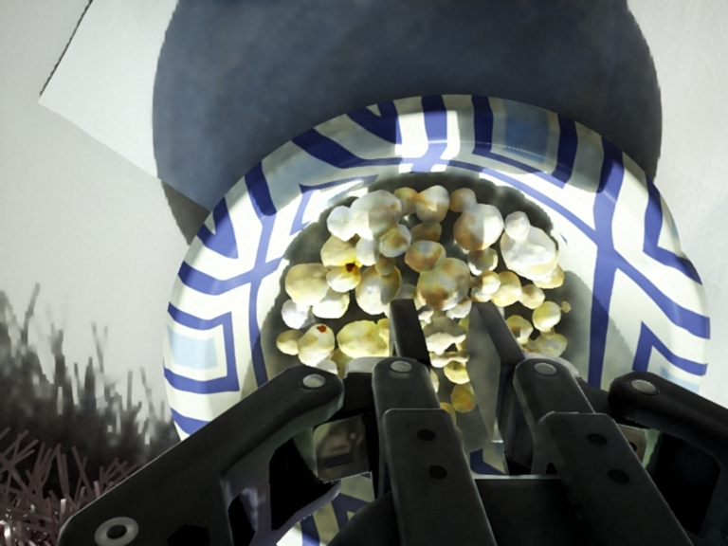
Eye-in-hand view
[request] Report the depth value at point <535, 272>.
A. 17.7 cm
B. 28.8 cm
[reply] A
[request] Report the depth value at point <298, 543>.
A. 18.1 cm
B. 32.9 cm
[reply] A
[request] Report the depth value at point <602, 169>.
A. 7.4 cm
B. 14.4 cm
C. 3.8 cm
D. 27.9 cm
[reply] B
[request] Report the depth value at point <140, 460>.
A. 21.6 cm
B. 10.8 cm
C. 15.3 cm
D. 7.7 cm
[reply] A
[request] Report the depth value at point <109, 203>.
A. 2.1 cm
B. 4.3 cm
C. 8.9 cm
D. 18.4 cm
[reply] D
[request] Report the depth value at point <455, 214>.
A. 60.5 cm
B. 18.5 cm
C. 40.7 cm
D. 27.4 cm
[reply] B
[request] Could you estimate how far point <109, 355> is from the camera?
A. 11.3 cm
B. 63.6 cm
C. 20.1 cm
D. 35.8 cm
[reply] C
